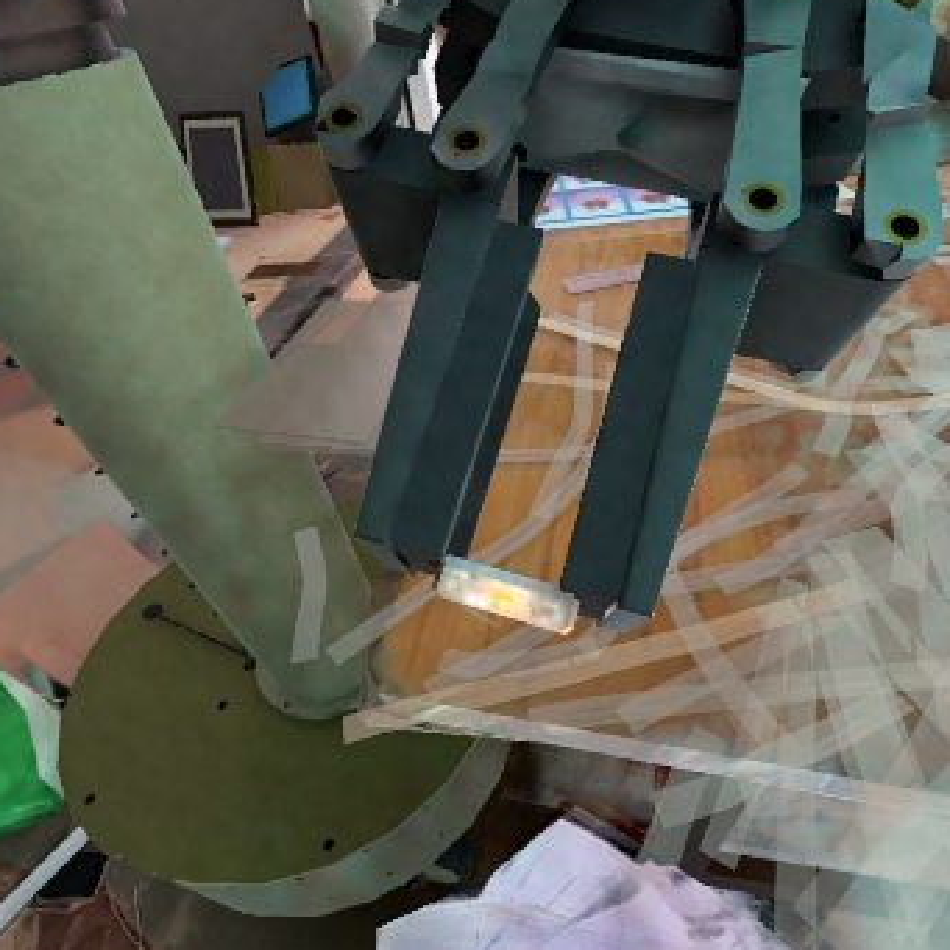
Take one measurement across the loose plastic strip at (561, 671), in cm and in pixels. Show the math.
Real size ≈ 13.5 cm
Edges: (342, 729), (682, 640)
Size in the image = √((682 − 342)² + (729 − 640)²) = 351 px
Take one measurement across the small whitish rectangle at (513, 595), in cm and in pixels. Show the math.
Real size ≈ 2.0 cm
Edges: (437, 573), (576, 614)
Size in the image = √((576 − 437)² + (614 − 573)²) = 145 px
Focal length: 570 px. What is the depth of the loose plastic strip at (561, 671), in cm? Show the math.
Depth = focal length × real size ÷ size in the image = 570 × 13.5 ÷ 351 = 21.9 cm
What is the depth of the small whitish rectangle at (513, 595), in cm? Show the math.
Depth = focal length × real size ÷ size in the image = 570 × 2.0 ÷ 145 = 7.9 cm
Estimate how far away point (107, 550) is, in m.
1.40
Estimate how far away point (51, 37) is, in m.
0.28
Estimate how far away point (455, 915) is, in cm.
43.7
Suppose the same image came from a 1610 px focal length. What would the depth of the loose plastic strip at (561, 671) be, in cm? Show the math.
Depth = focal length × real size ÷ size in the image = 1610 × 13.5 ÷ 351 = 61.9 cm
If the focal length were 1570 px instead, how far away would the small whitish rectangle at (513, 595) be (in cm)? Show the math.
Depth = focal length × real size ÷ size in the image = 1570 × 2.0 ÷ 145 = 21.7 cm
